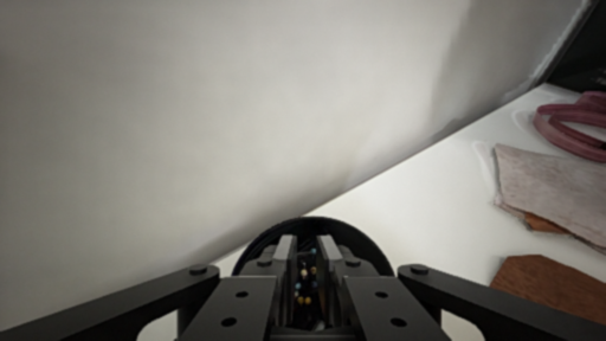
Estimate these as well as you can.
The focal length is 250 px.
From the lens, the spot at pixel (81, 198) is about 11.8 centimetres away.
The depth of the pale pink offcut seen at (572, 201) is 24.0 centimetres.
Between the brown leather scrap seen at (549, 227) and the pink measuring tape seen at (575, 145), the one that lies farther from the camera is the pink measuring tape.
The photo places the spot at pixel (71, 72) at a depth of 9.2 centimetres.
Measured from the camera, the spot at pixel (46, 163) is 10.3 centimetres away.
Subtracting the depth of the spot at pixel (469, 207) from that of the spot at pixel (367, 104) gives -4.2 centimetres.
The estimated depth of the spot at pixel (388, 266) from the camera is 12.9 centimetres.
